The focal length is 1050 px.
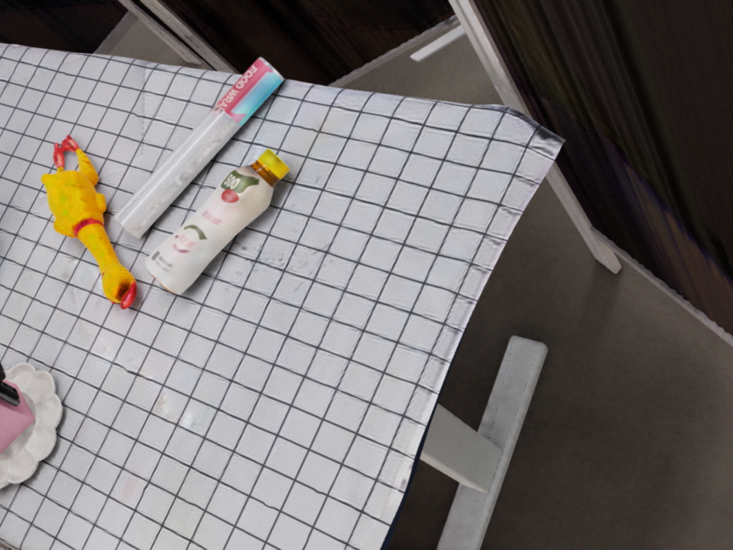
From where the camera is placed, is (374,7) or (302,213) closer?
(302,213)

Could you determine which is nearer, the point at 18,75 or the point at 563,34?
the point at 563,34

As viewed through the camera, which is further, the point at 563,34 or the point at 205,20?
the point at 205,20

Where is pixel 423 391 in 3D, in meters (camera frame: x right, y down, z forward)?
(0.064, 0.131, 1.187)

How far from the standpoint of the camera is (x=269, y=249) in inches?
53.31

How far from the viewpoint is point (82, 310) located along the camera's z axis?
1.451 meters

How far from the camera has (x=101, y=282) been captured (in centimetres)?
145.6

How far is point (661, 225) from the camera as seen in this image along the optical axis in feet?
4.487

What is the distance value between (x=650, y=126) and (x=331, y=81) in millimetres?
1082

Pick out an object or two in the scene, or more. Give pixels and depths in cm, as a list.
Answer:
- plastic wrap roll (175, 170): 141.8 cm
- rubber chicken (86, 223): 144.9 cm
- white bottle (213, 227): 133.6 cm

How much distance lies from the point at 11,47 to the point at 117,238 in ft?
1.582

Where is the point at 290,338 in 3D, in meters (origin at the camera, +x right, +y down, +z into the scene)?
(-0.094, 0.078, 1.289)

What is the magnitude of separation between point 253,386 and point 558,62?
52.4 centimetres

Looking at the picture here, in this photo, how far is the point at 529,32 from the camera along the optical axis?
1150mm

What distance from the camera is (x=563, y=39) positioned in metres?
1.075

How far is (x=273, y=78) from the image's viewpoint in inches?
55.97

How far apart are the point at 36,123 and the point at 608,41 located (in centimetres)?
100.1

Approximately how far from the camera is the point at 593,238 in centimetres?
179.2
